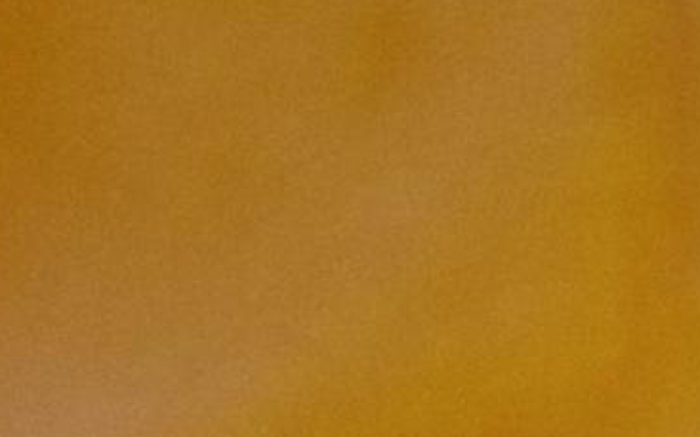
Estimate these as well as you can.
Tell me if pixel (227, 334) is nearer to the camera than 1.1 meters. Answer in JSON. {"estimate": true}
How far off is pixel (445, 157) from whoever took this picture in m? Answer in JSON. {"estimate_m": 0.463}
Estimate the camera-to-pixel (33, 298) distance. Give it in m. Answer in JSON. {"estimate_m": 0.491}
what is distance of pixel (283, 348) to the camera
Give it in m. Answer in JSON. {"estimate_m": 0.456}
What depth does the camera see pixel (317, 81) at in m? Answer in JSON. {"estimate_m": 0.488}
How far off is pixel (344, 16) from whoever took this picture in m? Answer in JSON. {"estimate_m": 0.493}
